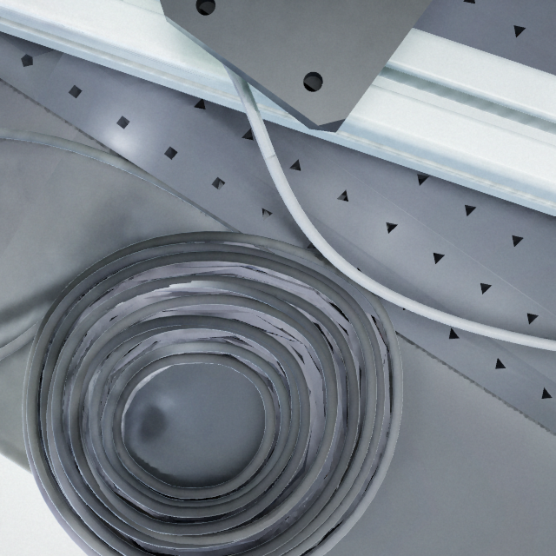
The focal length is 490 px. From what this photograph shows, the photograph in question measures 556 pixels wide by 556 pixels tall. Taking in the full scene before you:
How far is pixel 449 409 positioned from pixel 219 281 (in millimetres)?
128

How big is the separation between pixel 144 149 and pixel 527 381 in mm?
204

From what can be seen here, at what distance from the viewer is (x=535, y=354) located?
0.222 m

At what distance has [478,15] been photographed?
0.213 metres

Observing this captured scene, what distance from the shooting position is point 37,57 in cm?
21.8

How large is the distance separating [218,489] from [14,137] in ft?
0.622

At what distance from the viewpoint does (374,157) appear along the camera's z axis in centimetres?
21.8

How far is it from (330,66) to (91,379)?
6.75 inches

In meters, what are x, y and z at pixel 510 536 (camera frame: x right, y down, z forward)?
(0.115, 0.128, 0.240)

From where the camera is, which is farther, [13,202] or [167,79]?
[13,202]

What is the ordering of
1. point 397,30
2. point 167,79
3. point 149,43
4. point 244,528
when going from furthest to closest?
point 244,528 > point 167,79 > point 149,43 > point 397,30

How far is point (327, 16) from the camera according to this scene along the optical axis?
0.146 m

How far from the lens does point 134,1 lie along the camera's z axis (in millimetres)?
187

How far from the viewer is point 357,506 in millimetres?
226

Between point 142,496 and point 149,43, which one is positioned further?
point 142,496

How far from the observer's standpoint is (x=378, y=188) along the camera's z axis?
21.9cm

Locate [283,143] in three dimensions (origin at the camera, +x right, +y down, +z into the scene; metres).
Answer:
(0.003, -0.060, 0.218)

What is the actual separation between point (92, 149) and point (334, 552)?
0.228 metres

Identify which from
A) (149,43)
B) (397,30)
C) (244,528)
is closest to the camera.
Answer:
(397,30)

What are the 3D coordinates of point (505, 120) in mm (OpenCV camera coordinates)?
(88, -61, 187)

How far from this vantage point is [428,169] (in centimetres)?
20.5

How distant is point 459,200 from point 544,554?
0.181 m

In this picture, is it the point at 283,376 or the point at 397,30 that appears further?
the point at 283,376
